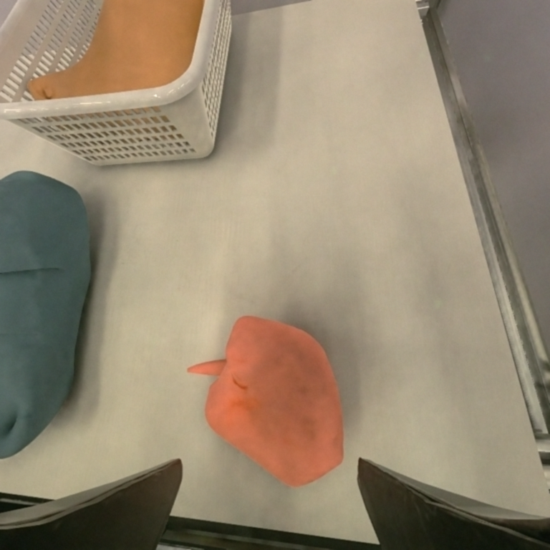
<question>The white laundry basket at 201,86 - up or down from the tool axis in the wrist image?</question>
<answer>Up, as the camera sees it.</answer>
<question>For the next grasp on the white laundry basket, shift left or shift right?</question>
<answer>The white laundry basket? left.</answer>
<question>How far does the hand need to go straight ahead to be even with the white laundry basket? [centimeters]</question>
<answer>16.1 cm along the approach axis.</answer>
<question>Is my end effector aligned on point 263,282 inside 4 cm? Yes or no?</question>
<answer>No</answer>
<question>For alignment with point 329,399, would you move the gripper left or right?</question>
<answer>From what I can see, right.</answer>
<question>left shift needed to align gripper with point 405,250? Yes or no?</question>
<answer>No</answer>
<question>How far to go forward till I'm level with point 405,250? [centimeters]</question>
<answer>14.0 cm.</answer>
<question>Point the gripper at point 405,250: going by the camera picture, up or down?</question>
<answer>I'd say up.</answer>
